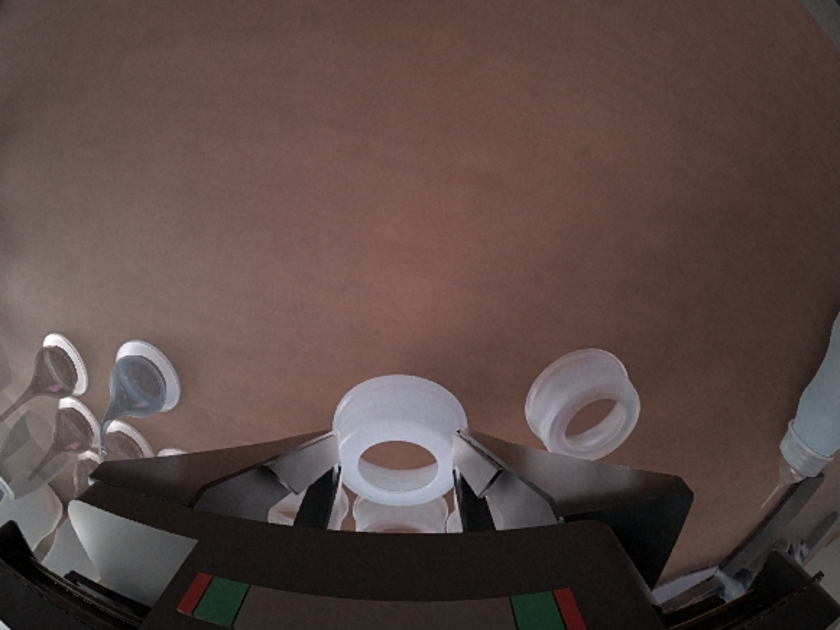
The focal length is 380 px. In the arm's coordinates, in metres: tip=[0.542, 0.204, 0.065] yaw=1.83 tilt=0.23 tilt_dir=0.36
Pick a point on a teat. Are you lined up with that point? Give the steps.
Teat: at (143, 369)
Spot straight below the gripper: (400, 407)
Gap right in the image ~ -0.098 m
Gap up in the image ~ 0.020 m
Image right, in the arm's axes = (cos(yaw), sin(yaw)) = (cos(1.83), sin(1.83)) = (-0.256, 0.967)
Image up, in the arm's axes = (-sin(yaw), cos(yaw)) = (-0.967, -0.256)
Move = gap right * image right + gap up * image up = -0.098 * (-0.256, 0.967) + 0.020 * (-0.967, -0.256) = (0.006, -0.100) m
Goal = tip + move = (0.542, 0.204) + (0.006, -0.100) = (0.548, 0.104) m
Distance to move = sqrt(0.006**2 + (-0.100)**2) = 0.100 m
Lined up (within 0.02 m)? 0.100 >= 0.02, so no
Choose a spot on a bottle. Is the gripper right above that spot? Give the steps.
Bottle: at (823, 412)
Spot straight below the gripper: (400, 407)
Gap right in the image ~ 0.242 m
Gap up in the image ~ -0.013 m
Image right, in the arm's axes = (cos(yaw), sin(yaw)) = (cos(1.83), sin(1.83)) = (-0.256, 0.967)
Image up, in the arm's axes = (-sin(yaw), cos(yaw)) = (-0.967, -0.256)
Move = gap right * image right + gap up * image up = 0.242 * (-0.256, 0.967) + (-0.013) * (-0.967, -0.256) = (-0.049, 0.237) m
Goal = tip + move = (0.542, 0.204) + (-0.049, 0.237) = (0.493, 0.441) m
Distance to move = sqrt((-0.049)**2 + 0.237**2) = 0.242 m
Lined up (within 0.02 m)? 0.242 >= 0.02, so no
